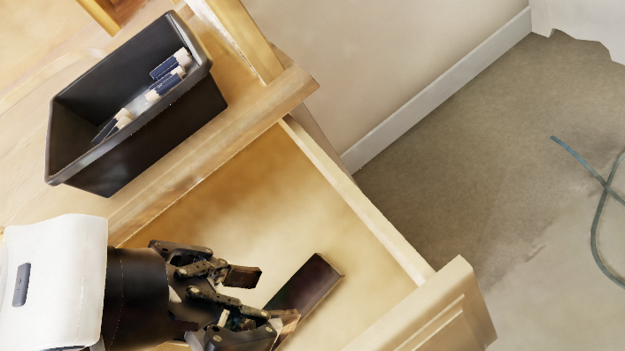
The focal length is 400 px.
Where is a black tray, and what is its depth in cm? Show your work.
Location: (139, 147)
Edges: (44, 175), (207, 51)
Size in the image = sqrt((207 - 44)^2 + (175 - 51)^2) = 205 px
Physical size: about 17.3 cm
Depth = focal length * physical size / size in the image = 400 * 17.3 / 205 = 33.8 cm
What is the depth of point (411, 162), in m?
1.242
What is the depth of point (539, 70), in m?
1.231
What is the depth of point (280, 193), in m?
0.514
